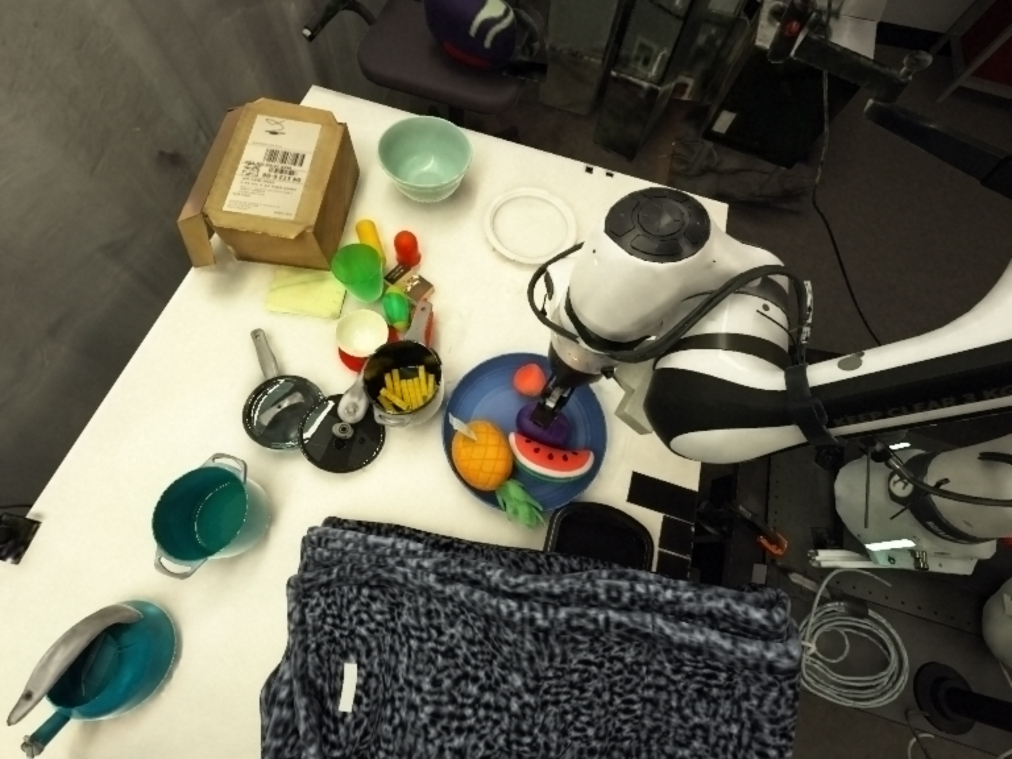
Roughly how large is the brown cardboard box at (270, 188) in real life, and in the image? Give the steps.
True size ≈ 28.2 cm
Edges: (250, 262), (295, 104)
Size in pixels = √((295 − 250)² + (262 − 104)²) = 164 px
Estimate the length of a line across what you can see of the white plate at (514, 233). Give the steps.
True size ≈ 17.6 cm
Edges: (483, 225), (576, 225)
Size in pixels = 576 − 483 = 93 px
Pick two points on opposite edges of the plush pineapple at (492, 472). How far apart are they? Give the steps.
True size ≈ 6.6 cm
Edges: (470, 484), (512, 462)
Size in pixels = √((512 − 470)² + (484 − 462)²) = 47 px
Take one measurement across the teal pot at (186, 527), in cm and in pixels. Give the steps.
True size ≈ 11.9 cm
Edges: (176, 479), (227, 557)
Size in pixels = √((227 − 176)² + (557 − 479)²) = 93 px
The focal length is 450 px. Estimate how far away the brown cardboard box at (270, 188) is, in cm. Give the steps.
Depth = focal length × true size / size in pixels = 450 × 28.2 / 164 = 77.4 cm
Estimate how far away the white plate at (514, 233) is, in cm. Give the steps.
Depth = focal length × true size / size in pixels = 450 × 17.6 / 93 = 85.2 cm
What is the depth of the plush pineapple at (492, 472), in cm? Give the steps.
Depth = focal length × true size / size in pixels = 450 × 6.6 / 47 = 63.2 cm
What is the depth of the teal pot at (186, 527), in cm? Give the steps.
Depth = focal length × true size / size in pixels = 450 × 11.9 / 93 = 57.6 cm
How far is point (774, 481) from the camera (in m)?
0.743
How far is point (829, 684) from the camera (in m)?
0.641
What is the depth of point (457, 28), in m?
1.133
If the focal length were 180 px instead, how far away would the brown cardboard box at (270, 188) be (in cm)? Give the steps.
Depth = focal length × true size / size in pixels = 180 × 28.2 / 164 = 31.0 cm
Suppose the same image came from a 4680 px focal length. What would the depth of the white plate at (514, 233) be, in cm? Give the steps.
Depth = focal length × true size / size in pixels = 4680 × 17.6 / 93 = 885.7 cm
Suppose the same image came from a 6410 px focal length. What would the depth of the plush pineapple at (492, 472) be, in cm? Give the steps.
Depth = focal length × true size / size in pixels = 6410 × 6.6 / 47 = 900.1 cm
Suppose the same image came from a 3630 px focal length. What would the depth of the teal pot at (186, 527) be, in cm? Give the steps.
Depth = focal length × true size / size in pixels = 3630 × 11.9 / 93 = 464.5 cm
